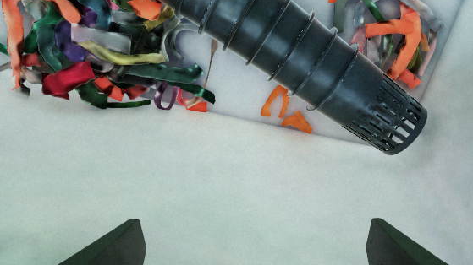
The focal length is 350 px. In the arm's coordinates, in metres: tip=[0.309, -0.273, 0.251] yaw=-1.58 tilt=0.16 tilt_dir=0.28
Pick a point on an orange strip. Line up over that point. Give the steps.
Orange strip: pixel (264, 109)
Where the gripper would land: (274, 76)
Offset right in the picture ≈ -0.012 m
Offset up in the picture ≈ -0.037 m
Picture right, in the arm's axes = (cos(yaw), sin(yaw)) = (cos(-1.58), sin(-1.58)) = (-0.009, -1.000)
Picture up, in the arm's axes = (-sin(yaw), cos(yaw)) = (1.000, -0.009)
Move = offset right · picture right + offset up · picture up = -0.012 · (-0.009, -1.000) + (-0.037) · (1.000, -0.009) = (-0.037, 0.012) m
Goal = tip + move = (0.309, -0.273) + (-0.037, 0.012) = (0.272, -0.261) m
Length of the move = √((-0.037)² + 0.012²) = 0.039 m
Lined up before moving (within 0.02 m)? 0.039 ≥ 0.02, so no
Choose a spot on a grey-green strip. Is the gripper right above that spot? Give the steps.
Grey-green strip: pixel (338, 14)
Where the gripper would land: (274, 76)
Offset right in the picture ≈ 0.065 m
Offset up in the picture ≈ 0.065 m
Picture right, in the arm's axes = (cos(yaw), sin(yaw)) = (cos(-1.58), sin(-1.58)) = (-0.009, -1.000)
Picture up, in the arm's axes = (-sin(yaw), cos(yaw)) = (1.000, -0.009)
Move = offset right · picture right + offset up · picture up = 0.065 · (-0.009, -1.000) + 0.065 · (1.000, -0.009) = (0.064, -0.066) m
Goal = tip + move = (0.309, -0.273) + (0.064, -0.066) = (0.373, -0.339) m
Length of the move = √(0.064² + (-0.066)²) = 0.092 m
Lined up (within 0.02 m)? 0.092 ≥ 0.02, so no
